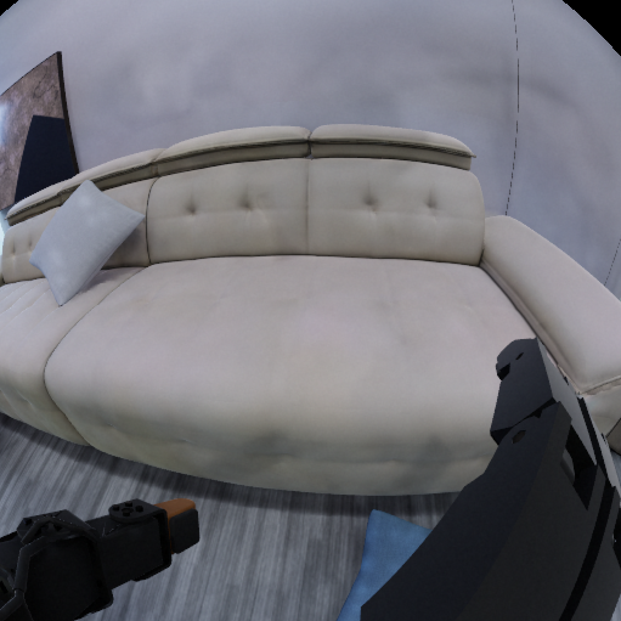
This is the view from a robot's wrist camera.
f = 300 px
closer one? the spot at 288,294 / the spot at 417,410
The spot at 417,410

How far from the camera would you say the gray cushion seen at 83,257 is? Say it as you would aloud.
Eight hundred twelve millimetres

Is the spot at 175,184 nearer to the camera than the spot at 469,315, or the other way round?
The spot at 469,315

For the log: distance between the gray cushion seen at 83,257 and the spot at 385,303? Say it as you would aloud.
Nine hundred sixty-nine millimetres

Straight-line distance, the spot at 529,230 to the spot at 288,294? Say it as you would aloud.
Eight hundred eighty-two millimetres

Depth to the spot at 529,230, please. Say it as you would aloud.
Eight hundred fifty-four millimetres

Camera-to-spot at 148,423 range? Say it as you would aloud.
Five hundred fourteen millimetres

